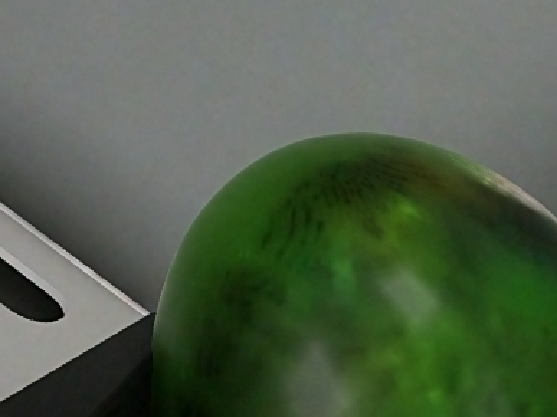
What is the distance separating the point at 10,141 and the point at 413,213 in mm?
180

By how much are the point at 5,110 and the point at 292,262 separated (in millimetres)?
178

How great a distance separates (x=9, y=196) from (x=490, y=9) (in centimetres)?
14.6

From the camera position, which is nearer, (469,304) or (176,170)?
(469,304)

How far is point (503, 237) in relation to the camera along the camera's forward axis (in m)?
0.078

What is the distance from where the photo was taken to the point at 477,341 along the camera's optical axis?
0.072 meters

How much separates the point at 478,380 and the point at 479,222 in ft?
0.052

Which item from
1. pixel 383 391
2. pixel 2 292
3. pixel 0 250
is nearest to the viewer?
pixel 383 391

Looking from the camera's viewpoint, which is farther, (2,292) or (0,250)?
(2,292)

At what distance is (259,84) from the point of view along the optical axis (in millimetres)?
212

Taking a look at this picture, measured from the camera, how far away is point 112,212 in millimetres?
223

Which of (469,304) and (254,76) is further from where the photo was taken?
(254,76)

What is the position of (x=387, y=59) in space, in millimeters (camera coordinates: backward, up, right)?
(-203, 40, 29)

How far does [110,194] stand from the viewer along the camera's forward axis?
0.223 metres

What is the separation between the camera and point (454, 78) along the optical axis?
0.655ft

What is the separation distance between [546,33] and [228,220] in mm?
139

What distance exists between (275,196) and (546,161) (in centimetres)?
13.2

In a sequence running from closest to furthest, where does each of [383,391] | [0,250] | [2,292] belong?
[383,391] → [0,250] → [2,292]

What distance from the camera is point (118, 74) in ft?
0.726

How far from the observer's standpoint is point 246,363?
76 mm

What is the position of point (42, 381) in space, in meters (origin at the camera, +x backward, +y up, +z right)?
(-0.083, -0.018, -0.025)

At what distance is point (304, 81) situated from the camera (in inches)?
8.22

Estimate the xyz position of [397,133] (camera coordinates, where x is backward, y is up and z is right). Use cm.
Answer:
(-20.3, 2.0, 3.1)
